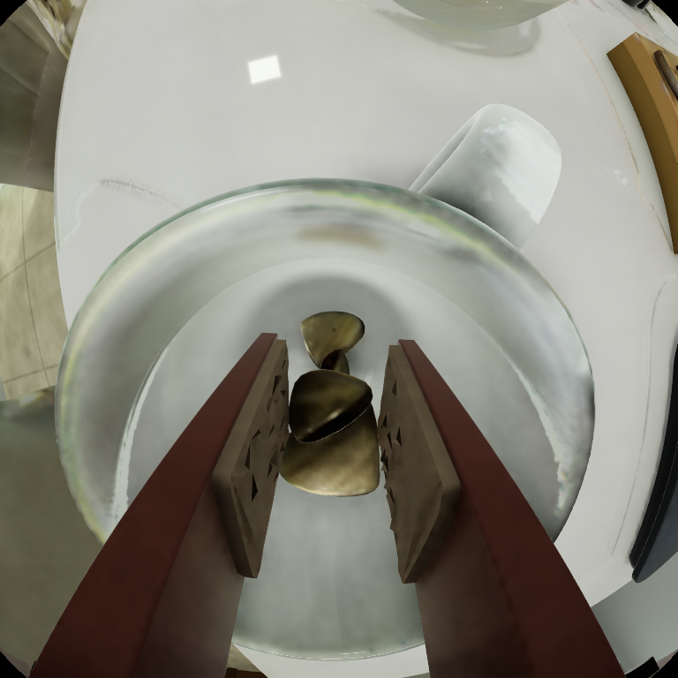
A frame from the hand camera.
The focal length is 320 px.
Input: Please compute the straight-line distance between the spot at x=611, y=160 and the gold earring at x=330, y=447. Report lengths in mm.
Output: 221 mm
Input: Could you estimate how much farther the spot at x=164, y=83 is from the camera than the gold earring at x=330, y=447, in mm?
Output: 44 mm
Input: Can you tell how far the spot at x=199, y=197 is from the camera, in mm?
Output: 125 mm
